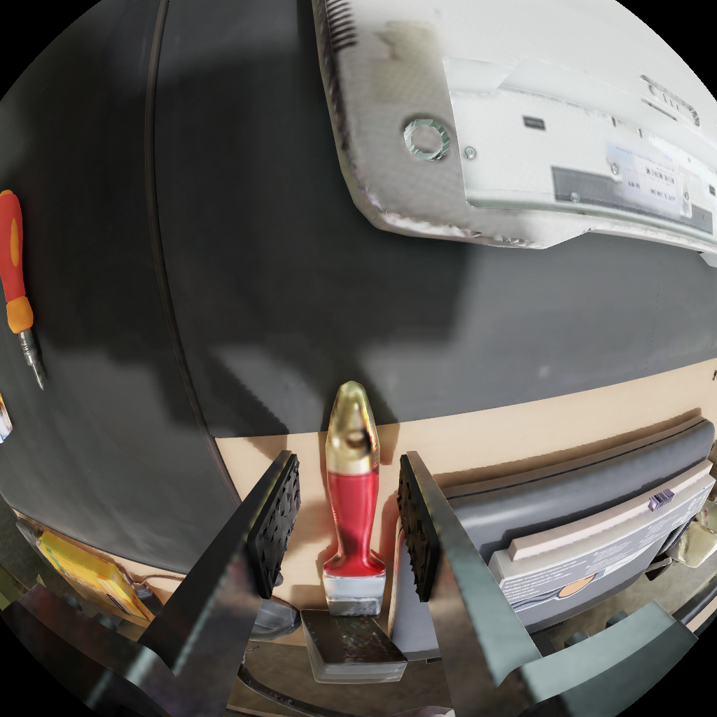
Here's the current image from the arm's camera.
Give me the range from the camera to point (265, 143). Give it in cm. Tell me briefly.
That's 7.9 cm.
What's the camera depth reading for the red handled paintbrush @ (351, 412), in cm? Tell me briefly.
10.1 cm from the camera.
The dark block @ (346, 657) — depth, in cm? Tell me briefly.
Depth: 12.1 cm.
